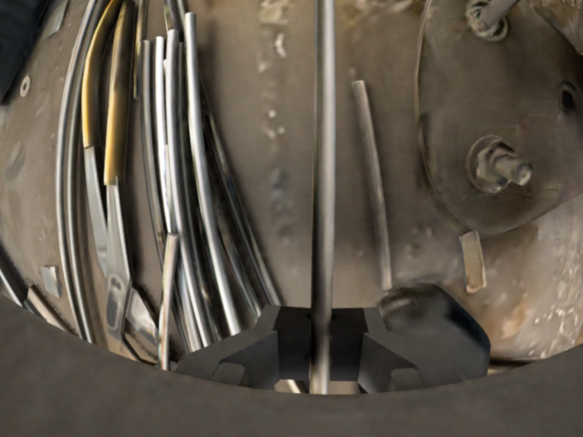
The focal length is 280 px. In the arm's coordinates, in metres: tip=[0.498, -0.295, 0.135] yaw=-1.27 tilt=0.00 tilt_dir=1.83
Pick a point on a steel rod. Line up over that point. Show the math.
Steel rod: at (181, 90)
Where the gripper would land: (324, 272)
Offset right in the image ≈ -0.067 m
Offset up in the image ≈ 0.087 m
Image right, in the arm's axes = (cos(yaw), sin(yaw)) = (cos(-1.27), sin(-1.27)) = (0.296, -0.955)
Image up, in the arm's axes = (-sin(yaw), cos(yaw)) = (0.955, 0.296)
Move = offset right · image right + offset up · image up = -0.067 · (0.296, -0.955) + 0.087 · (0.955, 0.296) = (0.063, 0.090) m
Target = tip + move = (0.498, -0.295) + (0.063, 0.090) = (0.561, -0.205) m
Length of the move = √(0.063² + 0.090²) = 0.110 m
Lined up to begin with (within 0.02 m)? 0.110 ≥ 0.02, so no
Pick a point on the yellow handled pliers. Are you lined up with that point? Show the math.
Yellow handled pliers: at (112, 253)
Where the gripper would land: (324, 272)
Offset right in the image ≈ -0.119 m
Offset up in the image ≈ 0.002 m
Image right, in the arm's axes = (cos(yaw), sin(yaw)) = (cos(-1.27), sin(-1.27)) = (0.296, -0.955)
Image up, in the arm's axes = (-sin(yaw), cos(yaw)) = (0.955, 0.296)
Move = offset right · image right + offset up · image up = -0.119 · (0.296, -0.955) + 0.002 · (0.955, 0.296) = (-0.033, 0.114) m
Target = tip + move = (0.498, -0.295) + (-0.033, 0.114) = (0.465, -0.181) m
Length of the move = √((-0.033)² + 0.114²) = 0.119 m
Lined up (within 0.02 m)? 0.119 ≥ 0.02, so no
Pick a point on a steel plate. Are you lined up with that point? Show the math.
Steel plate: at (502, 120)
Where the gripper would land: (324, 272)
Offset right in the image ≈ 0.081 m
Offset up in the image ≈ 0.073 m
Image right, in the arm's axes = (cos(yaw), sin(yaw)) = (cos(-1.27), sin(-1.27)) = (0.296, -0.955)
Image up, in the arm's axes = (-sin(yaw), cos(yaw)) = (0.955, 0.296)
Move = offset right · image right + offset up · image up = 0.081 · (0.296, -0.955) + 0.073 · (0.955, 0.296) = (0.094, -0.056) m
Target = tip + move = (0.498, -0.295) + (0.094, -0.056) = (0.592, -0.351) m
Length of the move = √(0.094² + (-0.056)²) = 0.109 m
Lined up (within 0.02 m)? 0.109 ≥ 0.02, so no
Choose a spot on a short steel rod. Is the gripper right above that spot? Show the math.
Short steel rod: at (372, 178)
Where the gripper would land: (324, 272)
Offset right in the image ≈ 0.021 m
Offset up in the image ≈ 0.046 m
Image right, in the arm's axes = (cos(yaw), sin(yaw)) = (cos(-1.27), sin(-1.27)) = (0.296, -0.955)
Image up, in the arm's axes = (-sin(yaw), cos(yaw)) = (0.955, 0.296)
Move = offset right · image right + offset up · image up = 0.021 · (0.296, -0.955) + 0.046 · (0.955, 0.296) = (0.050, -0.006) m
Target = tip + move = (0.498, -0.295) + (0.050, -0.006) = (0.548, -0.301) m
Length of the move = √(0.050² + (-0.006)²) = 0.050 m
Lined up (within 0.02 m)? 0.050 ≥ 0.02, so no
